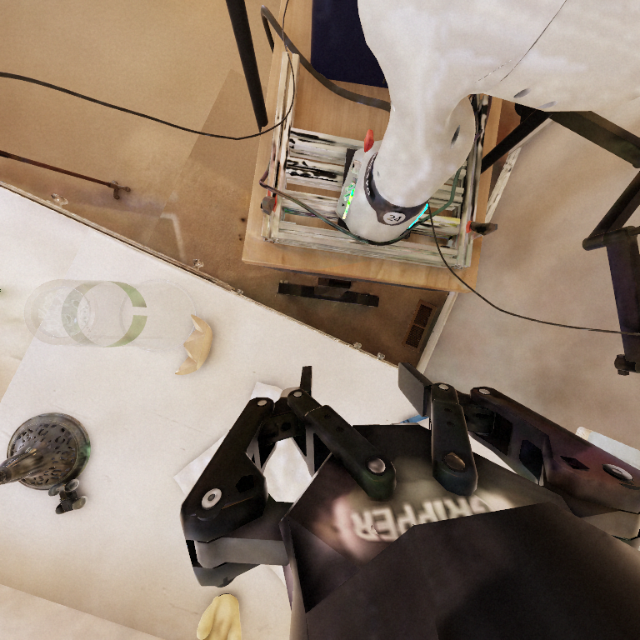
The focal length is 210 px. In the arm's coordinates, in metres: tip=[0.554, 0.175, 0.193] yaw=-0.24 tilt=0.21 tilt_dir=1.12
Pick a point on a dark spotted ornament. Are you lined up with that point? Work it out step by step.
Dark spotted ornament: pixel (34, 461)
Spot straight below the gripper: (333, 351)
Error right in the image ≈ -0.348 m
Error up in the image ≈ -0.104 m
Image right, in the arm's axes = (cos(yaw), sin(yaw)) = (cos(-0.24), sin(-0.24)) = (0.971, -0.238)
Image up, in the arm's axes = (-sin(yaw), cos(yaw)) = (0.238, 0.971)
Move = error right · image right + error up · image up = -0.348 · (0.971, -0.238) + (-0.104) · (0.238, 0.971) = (-0.363, -0.018) m
Target = tip + move = (0.554, 0.175) + (-0.363, -0.018) = (0.191, 0.157) m
Length of the move = √((-0.363)² + (-0.018)²) = 0.363 m
Lined up (within 0.02 m)? 0.363 ≥ 0.02, so no
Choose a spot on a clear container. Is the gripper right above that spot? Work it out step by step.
Clear container: pixel (67, 305)
Spot straight below the gripper: (333, 351)
Error right in the image ≈ -0.226 m
Error up in the image ≈ 0.062 m
Image right, in the arm's axes = (cos(yaw), sin(yaw)) = (cos(-0.24), sin(-0.24)) = (0.971, -0.238)
Image up, in the arm's axes = (-sin(yaw), cos(yaw)) = (0.238, 0.971)
Move = error right · image right + error up · image up = -0.226 · (0.971, -0.238) + 0.062 · (0.238, 0.971) = (-0.205, 0.114) m
Target = tip + move = (0.554, 0.175) + (-0.205, 0.114) = (0.349, 0.289) m
Length of the move = √((-0.205)² + 0.114²) = 0.235 m
Lined up (within 0.02 m)? 0.235 ≥ 0.02, so no
